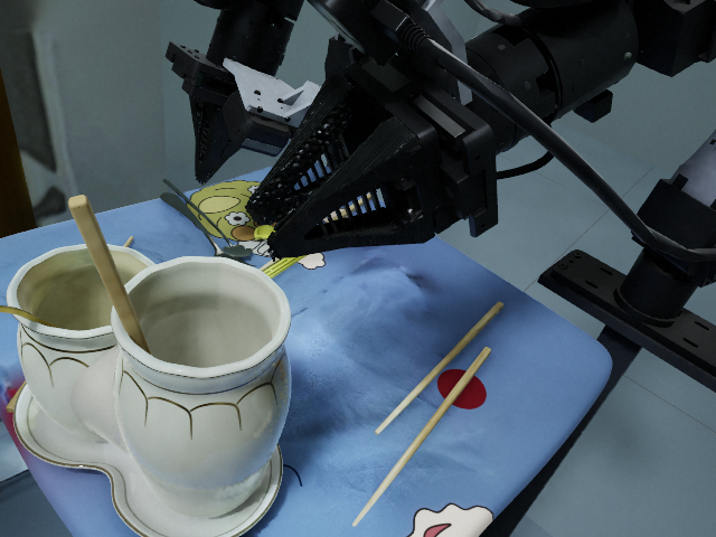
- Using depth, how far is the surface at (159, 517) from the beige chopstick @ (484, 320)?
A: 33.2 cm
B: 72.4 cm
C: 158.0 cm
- A
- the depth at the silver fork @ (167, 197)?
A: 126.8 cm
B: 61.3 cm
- B
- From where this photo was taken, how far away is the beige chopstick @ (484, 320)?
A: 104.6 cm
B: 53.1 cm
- B
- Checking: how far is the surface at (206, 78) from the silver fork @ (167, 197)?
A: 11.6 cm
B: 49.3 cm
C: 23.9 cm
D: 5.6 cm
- C
